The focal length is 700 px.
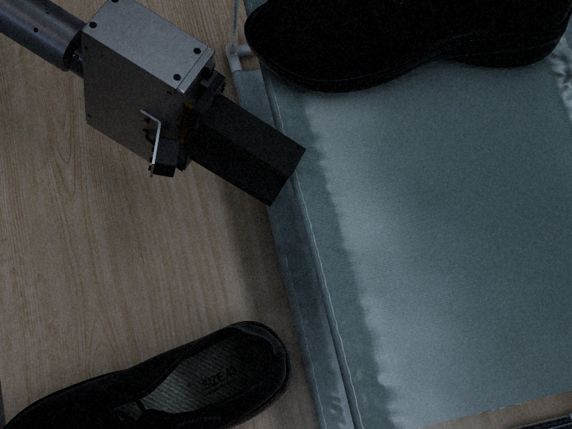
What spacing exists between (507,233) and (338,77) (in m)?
0.183

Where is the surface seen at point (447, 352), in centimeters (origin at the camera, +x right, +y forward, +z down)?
(12.1, 52.5, 10.3)

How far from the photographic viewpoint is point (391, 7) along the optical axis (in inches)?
20.46

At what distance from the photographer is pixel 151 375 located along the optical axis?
567 millimetres

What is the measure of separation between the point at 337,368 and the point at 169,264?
202 mm

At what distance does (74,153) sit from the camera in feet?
2.487

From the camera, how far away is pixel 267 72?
0.577 metres

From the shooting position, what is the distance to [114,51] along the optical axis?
1.585 ft

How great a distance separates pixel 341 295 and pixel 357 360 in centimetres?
5.0

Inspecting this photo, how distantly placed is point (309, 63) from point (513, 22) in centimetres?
16.3

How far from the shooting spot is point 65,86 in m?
0.782

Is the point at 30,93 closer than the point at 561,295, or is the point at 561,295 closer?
the point at 561,295

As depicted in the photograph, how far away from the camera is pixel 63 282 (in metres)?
0.714

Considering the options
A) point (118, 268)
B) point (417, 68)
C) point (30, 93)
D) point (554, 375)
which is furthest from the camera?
point (30, 93)

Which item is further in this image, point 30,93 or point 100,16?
point 30,93

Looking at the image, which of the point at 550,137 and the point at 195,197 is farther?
the point at 195,197

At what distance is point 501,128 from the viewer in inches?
23.09

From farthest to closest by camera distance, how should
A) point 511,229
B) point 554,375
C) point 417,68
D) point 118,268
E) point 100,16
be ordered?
point 118,268
point 417,68
point 511,229
point 554,375
point 100,16

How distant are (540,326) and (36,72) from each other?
58.8 cm

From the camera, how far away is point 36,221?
0.732m

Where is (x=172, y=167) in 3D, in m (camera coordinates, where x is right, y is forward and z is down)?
(-0.086, 0.530, -0.036)

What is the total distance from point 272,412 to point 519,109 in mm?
365

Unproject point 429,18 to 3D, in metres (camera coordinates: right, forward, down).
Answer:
(0.108, 0.528, -0.147)
